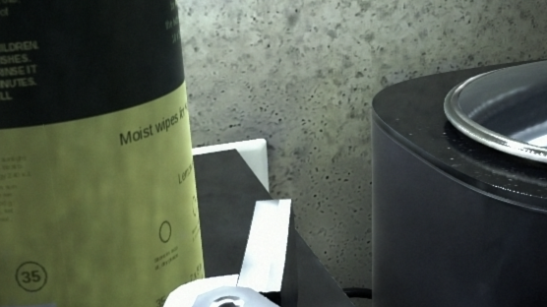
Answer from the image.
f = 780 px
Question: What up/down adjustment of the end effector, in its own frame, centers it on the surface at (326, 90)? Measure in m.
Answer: It's 0.098 m down.

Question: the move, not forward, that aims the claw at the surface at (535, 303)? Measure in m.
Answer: Jog 0.068 m right and 0.145 m down.

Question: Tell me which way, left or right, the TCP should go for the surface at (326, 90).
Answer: Left, no doubt.

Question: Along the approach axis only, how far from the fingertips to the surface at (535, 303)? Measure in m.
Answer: About 0.200 m, forward only.

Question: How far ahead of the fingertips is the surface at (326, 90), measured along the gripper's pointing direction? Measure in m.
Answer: 0.434 m more.

